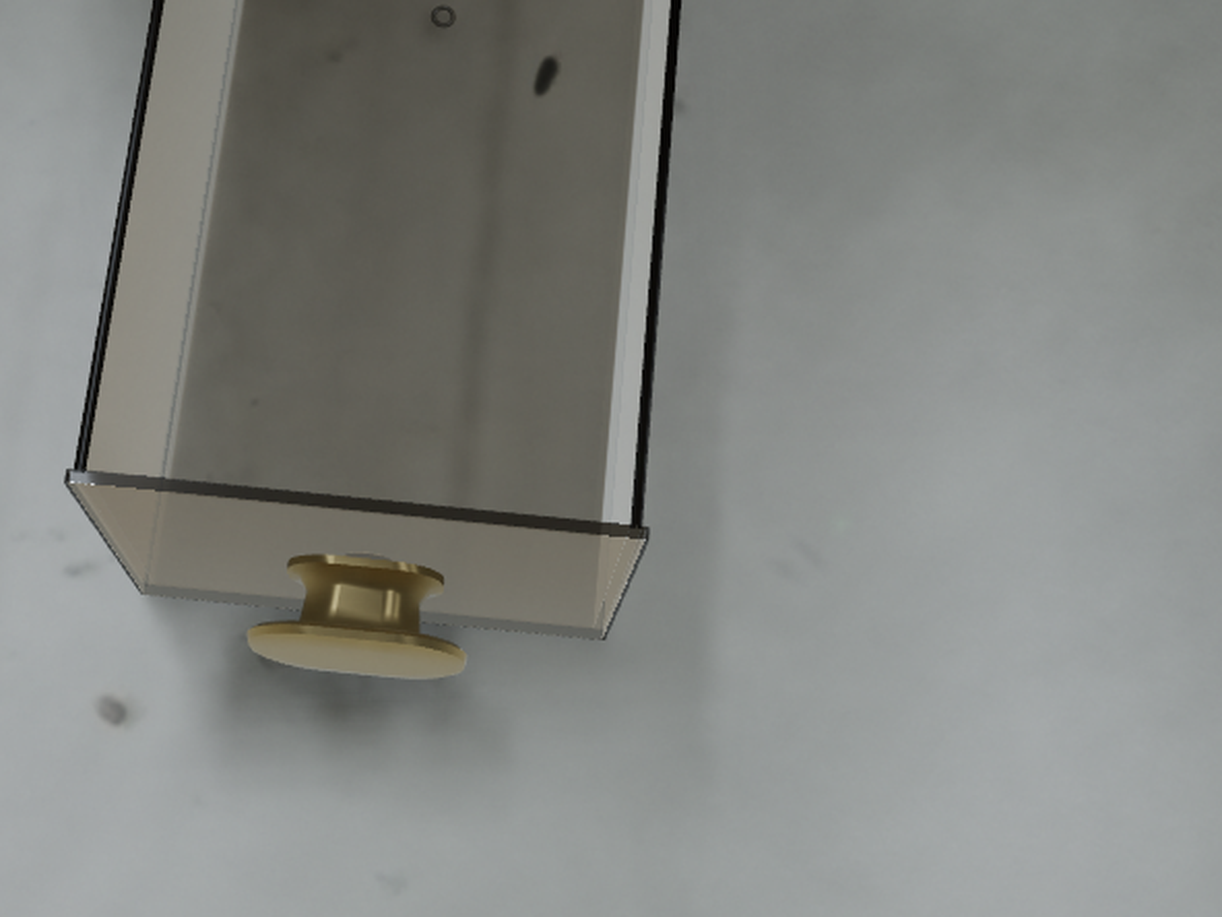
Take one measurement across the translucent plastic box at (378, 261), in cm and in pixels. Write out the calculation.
Physical span ≈ 7.6 cm
Edge pixels: (111, 245), (660, 279)
Span in pixels = √((660 - 111)² + (279 - 245)²) = 550 px
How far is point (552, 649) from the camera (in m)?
0.28
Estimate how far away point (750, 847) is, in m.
0.28
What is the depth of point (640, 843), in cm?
27.7
